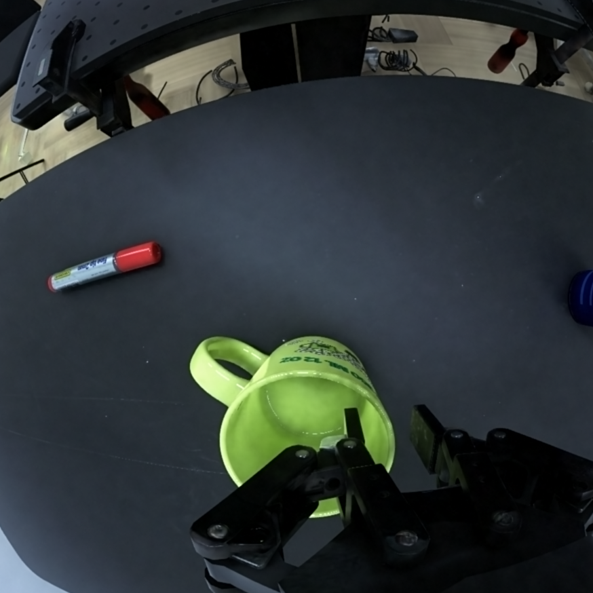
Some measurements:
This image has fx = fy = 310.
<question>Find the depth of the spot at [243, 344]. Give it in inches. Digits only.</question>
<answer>8.3</answer>
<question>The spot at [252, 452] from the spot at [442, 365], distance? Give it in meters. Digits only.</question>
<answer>0.155</answer>
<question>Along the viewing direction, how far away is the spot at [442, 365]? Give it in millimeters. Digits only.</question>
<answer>220</answer>
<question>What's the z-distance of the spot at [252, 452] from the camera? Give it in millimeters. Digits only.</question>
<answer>168</answer>
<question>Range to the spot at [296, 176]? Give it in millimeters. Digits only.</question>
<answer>224</answer>
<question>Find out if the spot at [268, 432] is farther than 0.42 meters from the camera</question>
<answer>no</answer>
